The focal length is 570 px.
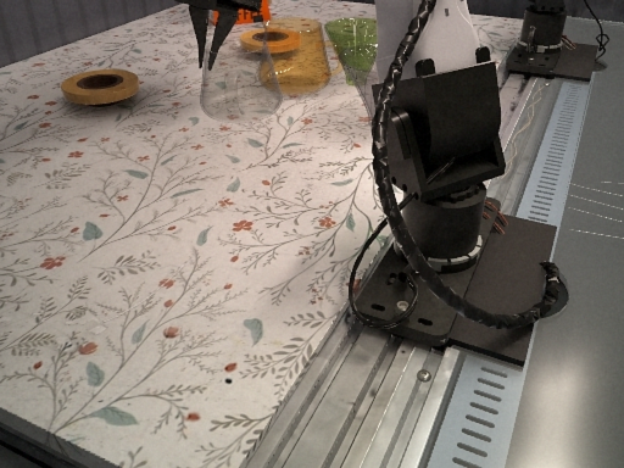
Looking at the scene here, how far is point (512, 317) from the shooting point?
38.5cm

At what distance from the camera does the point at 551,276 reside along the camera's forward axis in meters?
0.44

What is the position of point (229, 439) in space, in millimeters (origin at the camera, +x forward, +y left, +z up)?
(337, 48, -121)

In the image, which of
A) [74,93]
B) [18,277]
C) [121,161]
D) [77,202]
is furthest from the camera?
[74,93]

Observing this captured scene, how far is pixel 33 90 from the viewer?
2.665ft

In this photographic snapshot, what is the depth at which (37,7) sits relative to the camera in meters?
0.98

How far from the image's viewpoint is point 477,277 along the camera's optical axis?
0.45 metres

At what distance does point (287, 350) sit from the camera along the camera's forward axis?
39.6cm

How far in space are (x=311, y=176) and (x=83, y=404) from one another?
0.33m

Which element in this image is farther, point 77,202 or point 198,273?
point 77,202

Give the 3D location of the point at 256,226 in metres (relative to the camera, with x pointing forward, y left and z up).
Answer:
(0.526, 0.051, 0.007)

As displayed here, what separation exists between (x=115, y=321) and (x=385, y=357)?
199mm

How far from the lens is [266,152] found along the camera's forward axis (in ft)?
2.13

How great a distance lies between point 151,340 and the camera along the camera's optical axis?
40.4cm

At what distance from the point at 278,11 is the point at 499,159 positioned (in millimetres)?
882

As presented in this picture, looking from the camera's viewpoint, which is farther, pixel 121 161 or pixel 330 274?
pixel 121 161

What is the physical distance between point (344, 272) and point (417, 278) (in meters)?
0.06
